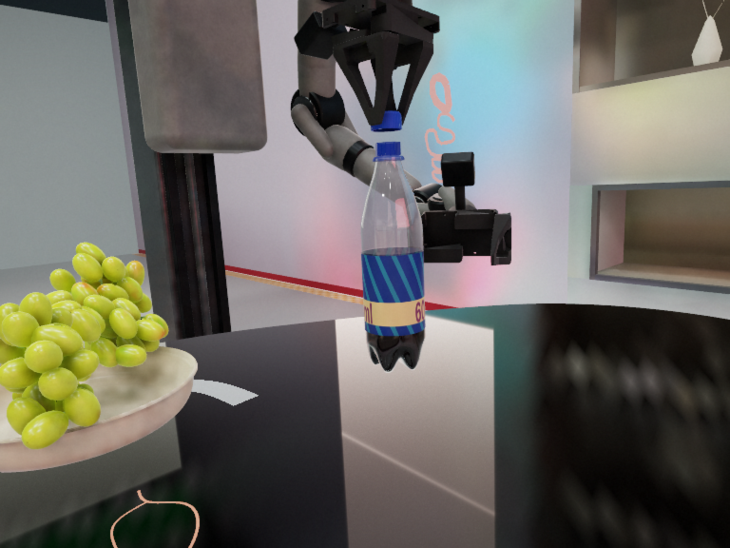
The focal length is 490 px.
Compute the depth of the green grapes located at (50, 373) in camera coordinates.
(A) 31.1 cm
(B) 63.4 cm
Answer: (A) 31.1 cm
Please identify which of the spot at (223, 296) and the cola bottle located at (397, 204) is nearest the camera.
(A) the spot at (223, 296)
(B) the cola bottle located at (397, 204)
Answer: (B) the cola bottle located at (397, 204)
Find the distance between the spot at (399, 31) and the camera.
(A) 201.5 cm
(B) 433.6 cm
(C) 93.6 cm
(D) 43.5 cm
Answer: (D) 43.5 cm
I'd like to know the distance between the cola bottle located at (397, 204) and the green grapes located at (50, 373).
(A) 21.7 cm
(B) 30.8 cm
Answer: (B) 30.8 cm
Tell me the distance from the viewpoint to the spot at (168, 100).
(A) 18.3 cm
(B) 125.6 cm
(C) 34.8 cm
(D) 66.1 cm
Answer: (D) 66.1 cm
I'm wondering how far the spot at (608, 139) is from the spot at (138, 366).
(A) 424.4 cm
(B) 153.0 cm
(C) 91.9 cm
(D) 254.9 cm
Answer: (B) 153.0 cm
